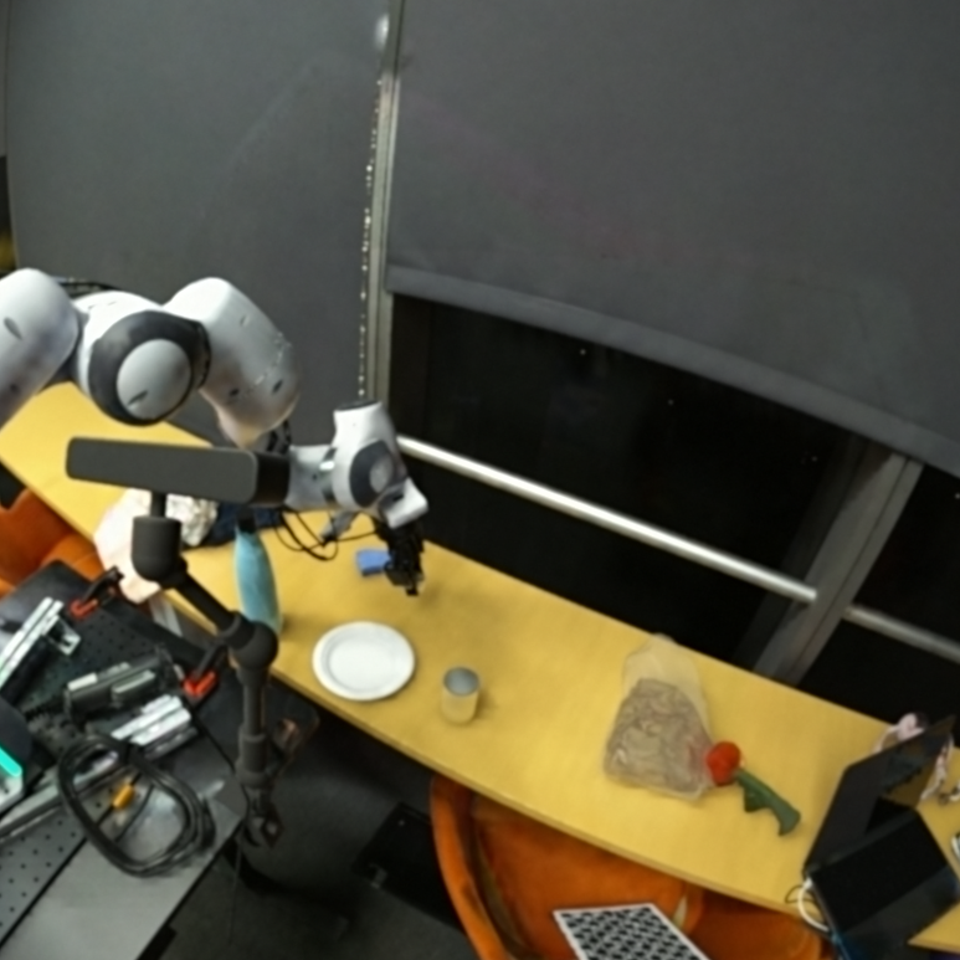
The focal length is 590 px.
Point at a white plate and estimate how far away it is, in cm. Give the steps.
Pixel: (369, 655)
Opposite edges: (314, 660), (413, 660)
Apparent span = 413 − 314 = 99 px
Actual span ≈ 17.2 cm
Distance from the camera = focal length × actual span ÷ apparent span = 590 × 17.2 ÷ 99 = 102.5 cm
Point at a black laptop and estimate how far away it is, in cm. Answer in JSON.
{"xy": [877, 867], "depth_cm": 67.4}
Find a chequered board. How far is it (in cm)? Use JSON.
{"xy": [655, 955], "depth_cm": 72.0}
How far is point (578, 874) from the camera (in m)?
0.96
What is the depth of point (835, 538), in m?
1.00
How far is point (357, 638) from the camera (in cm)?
102.6
